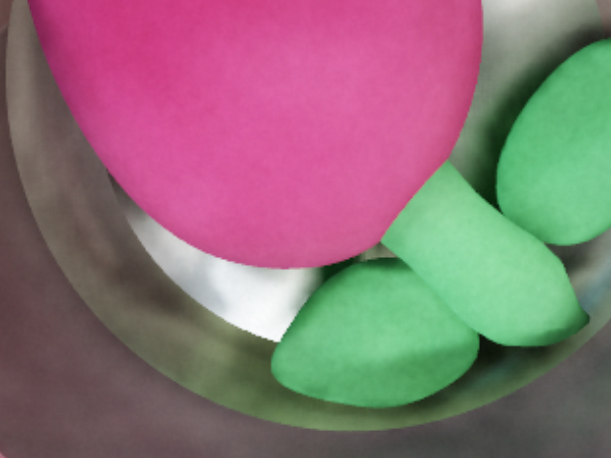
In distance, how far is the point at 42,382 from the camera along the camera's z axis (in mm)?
79

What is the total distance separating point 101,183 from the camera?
0.11m

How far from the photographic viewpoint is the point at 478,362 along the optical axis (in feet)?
0.38

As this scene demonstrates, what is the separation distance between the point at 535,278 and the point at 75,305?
75 mm

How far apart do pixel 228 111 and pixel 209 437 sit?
2.02 inches

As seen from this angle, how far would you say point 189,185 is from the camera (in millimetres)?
84

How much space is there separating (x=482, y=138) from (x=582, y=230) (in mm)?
24

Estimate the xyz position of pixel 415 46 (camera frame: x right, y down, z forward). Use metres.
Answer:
(0.014, -0.023, 0.080)

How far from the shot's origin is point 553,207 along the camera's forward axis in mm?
103

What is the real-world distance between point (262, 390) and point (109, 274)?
36mm

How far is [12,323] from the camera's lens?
8.2 centimetres

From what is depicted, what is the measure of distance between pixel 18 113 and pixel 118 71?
0.04m

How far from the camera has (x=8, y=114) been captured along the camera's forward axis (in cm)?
10.2

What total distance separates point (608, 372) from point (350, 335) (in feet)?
0.13

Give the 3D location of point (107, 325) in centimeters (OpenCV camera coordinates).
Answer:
(-3.6, 1.7, 10.6)

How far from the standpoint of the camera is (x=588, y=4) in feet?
0.37

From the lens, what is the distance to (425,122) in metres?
0.08

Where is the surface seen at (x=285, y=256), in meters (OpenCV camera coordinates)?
(-0.003, 0.004, 0.090)
